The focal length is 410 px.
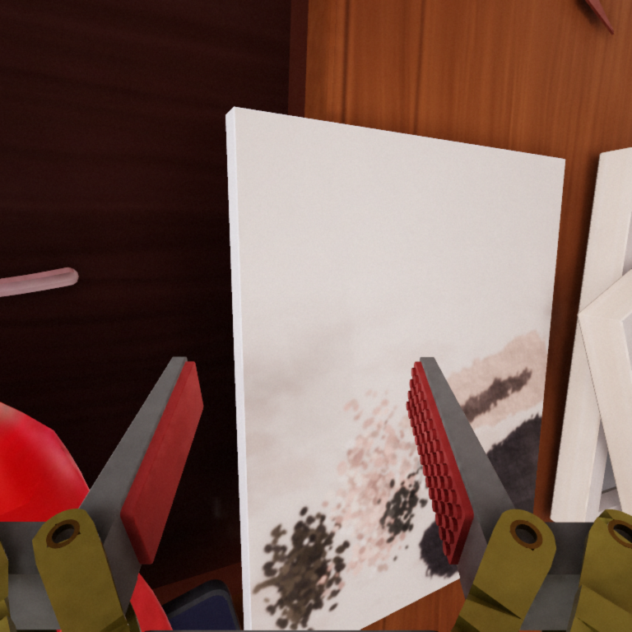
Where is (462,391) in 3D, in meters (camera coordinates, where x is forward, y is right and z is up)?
(0.236, 0.083, -0.043)

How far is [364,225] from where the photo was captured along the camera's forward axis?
189mm

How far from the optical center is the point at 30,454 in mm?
133

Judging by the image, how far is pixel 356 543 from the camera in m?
0.215

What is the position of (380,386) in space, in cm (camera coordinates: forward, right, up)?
(20.7, 3.2, -3.5)

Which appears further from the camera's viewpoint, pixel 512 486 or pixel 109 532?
pixel 512 486

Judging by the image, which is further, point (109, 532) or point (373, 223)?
point (373, 223)

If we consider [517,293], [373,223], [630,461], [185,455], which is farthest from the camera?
[630,461]

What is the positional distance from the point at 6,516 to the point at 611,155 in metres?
0.358

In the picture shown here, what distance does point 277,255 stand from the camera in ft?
0.562

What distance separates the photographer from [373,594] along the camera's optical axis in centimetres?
22.6

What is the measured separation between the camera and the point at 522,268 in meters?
0.245

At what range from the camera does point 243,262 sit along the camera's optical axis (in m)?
0.165

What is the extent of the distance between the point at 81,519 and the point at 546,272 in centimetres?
26.5

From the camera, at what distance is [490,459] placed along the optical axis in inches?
10.12

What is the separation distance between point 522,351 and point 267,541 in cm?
18.3

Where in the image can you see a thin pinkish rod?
[36, 282]

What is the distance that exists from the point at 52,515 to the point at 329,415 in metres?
0.112
